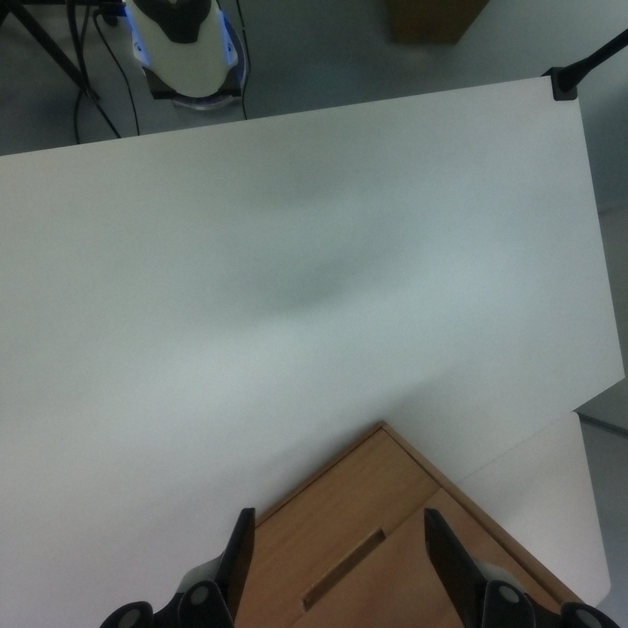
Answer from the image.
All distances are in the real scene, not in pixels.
If I drew a straight line from the spot at pixel (209, 301) to the spot at pixel (627, 240), how long would it be? Round it.
156 cm
Give me the direct distance from the spot at pixel (56, 236) to the spot at pixel (490, 352). Round it.
80 cm
Between the spot at pixel (549, 441) and the spot at pixel (295, 619), how far is it? Round it.
69 cm
Is the gap between the camera and the spot at pixel (56, 236) smaller than 10 cm? Reply YES or NO.
NO
Range to the spot at pixel (627, 240)? Round it.
93 cm
Which is closest to the camera between the spot at pixel (518, 497) and the spot at pixel (295, 619)?
the spot at pixel (295, 619)
I need to know which is nearer the camera, the spot at pixel (209, 301) or the spot at pixel (490, 352).
the spot at pixel (209, 301)
depth from camera for the spot at pixel (549, 441)
Round it.
57 cm
